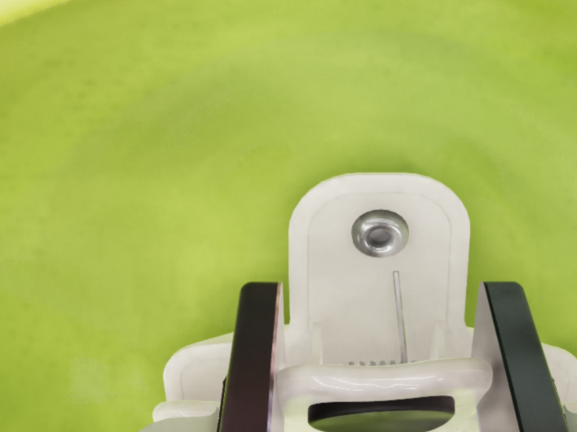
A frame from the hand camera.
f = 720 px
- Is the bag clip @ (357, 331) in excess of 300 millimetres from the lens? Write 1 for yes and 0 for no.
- 0
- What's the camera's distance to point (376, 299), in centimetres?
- About 13.9 centimetres.
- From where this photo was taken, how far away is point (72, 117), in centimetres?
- Roughly 12.5 centimetres.
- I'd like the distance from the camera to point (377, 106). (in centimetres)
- Roughly 14.0 centimetres.
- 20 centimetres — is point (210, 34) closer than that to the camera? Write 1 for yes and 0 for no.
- 1
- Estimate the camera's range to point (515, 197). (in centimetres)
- The camera is 15.1 centimetres from point (515, 197).
